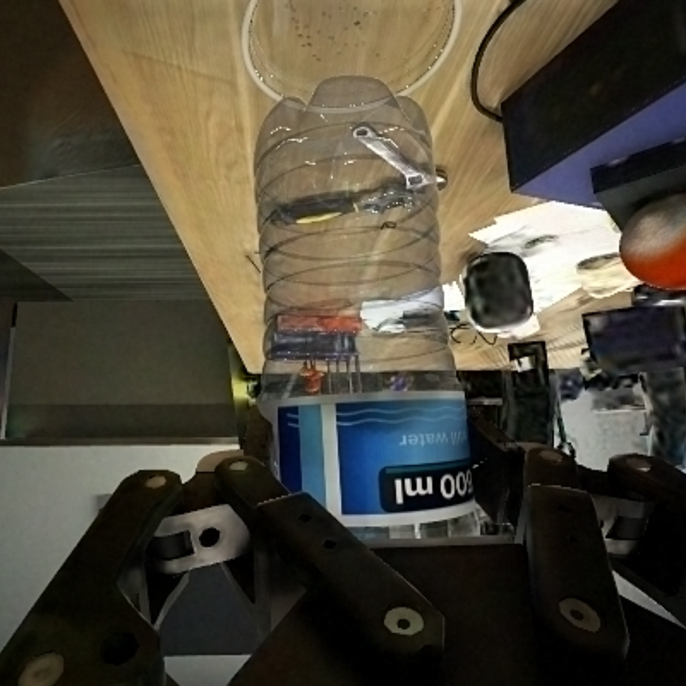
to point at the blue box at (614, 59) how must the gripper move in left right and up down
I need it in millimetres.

203 millimetres right; 159 millimetres up

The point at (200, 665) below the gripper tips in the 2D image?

yes

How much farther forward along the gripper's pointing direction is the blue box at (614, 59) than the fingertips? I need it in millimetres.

approximately 201 millimetres

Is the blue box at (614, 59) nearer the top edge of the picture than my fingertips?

yes

